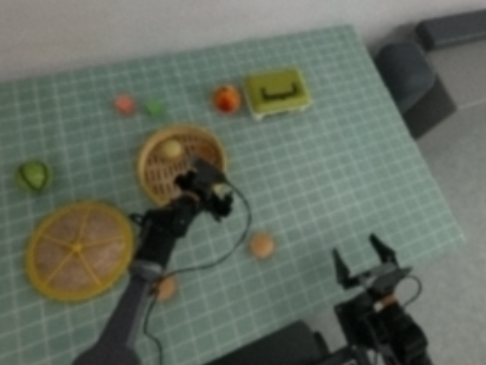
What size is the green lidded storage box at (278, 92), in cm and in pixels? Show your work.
Physical span ~ 18.0 cm
Edges: (245, 99), (305, 87)
Span in the image = sqrt((305 - 245)**2 + (99 - 87)**2) = 61 px
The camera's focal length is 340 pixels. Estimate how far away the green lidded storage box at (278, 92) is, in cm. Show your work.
Depth = focal length * physical span / span in the image = 340 * 18.0 / 61 = 100.3 cm
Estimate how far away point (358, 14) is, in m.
1.256
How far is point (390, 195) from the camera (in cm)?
103.0
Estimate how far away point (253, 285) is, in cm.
85.5
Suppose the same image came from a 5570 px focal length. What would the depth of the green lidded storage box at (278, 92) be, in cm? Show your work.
Depth = focal length * physical span / span in the image = 5570 * 18.0 / 61 = 1643.6 cm
